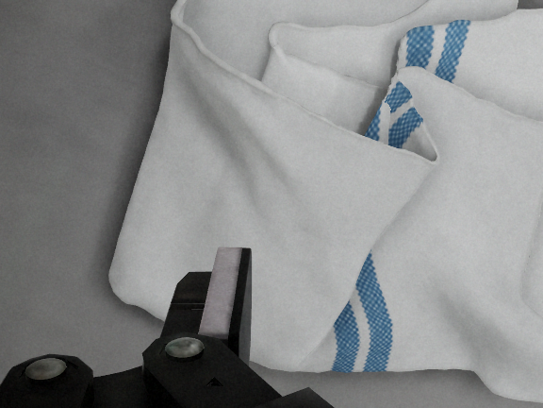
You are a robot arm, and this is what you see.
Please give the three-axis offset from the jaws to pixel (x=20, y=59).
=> Head 142 millimeters to the left, 18 millimeters up and 163 millimeters forward.
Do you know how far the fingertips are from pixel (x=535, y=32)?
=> 172 millimeters in a straight line.
